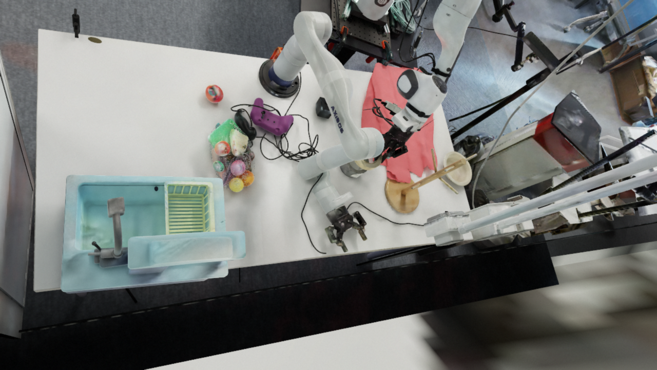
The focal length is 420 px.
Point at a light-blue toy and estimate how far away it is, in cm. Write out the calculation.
Pixel: (213, 229)
Edge pixels: (188, 181), (190, 231)
Size in the image = sqrt((190 - 188)**2 + (231 - 181)**2) = 50 px
Real size ~ 14.3 cm
Distance from the camera = focal length * real size / size in the image = 420 * 14.3 / 50 = 120.1 cm
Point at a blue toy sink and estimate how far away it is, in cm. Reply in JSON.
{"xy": [124, 243], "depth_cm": 114.0}
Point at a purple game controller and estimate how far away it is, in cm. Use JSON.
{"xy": [278, 126], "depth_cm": 144.0}
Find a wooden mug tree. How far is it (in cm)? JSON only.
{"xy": [402, 195], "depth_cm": 164.3}
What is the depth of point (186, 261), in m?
0.899
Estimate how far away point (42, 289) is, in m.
1.032
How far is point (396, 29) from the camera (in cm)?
189.1
